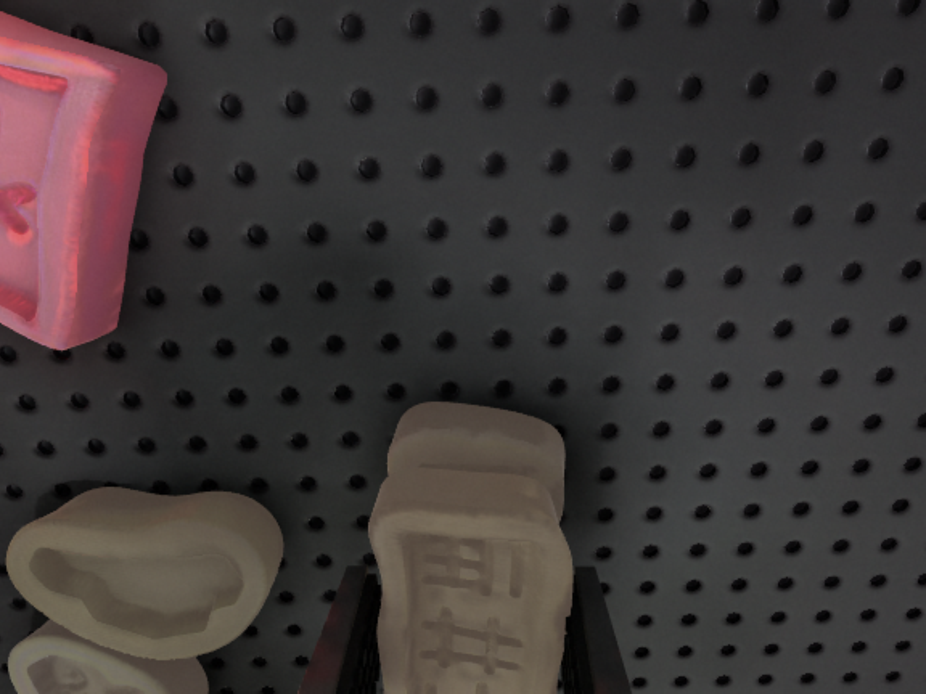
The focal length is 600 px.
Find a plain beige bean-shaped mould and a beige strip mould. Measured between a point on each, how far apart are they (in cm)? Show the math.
Plain beige bean-shaped mould: pixel (163, 545), depth: about 14.6 cm
Beige strip mould: pixel (487, 635), depth: about 12.8 cm
Gap in the image plane: about 8.1 cm
Depth gap = 14.6 - 12.8 = 1.8 cm
Straight-line distance = sqrt(gap in the image plane^2 + depth gap^2) = sqrt(8.1^2 + 1.8^2) = 8.3 cm
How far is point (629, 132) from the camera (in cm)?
12.0
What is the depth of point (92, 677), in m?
0.17
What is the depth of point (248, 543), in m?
0.14
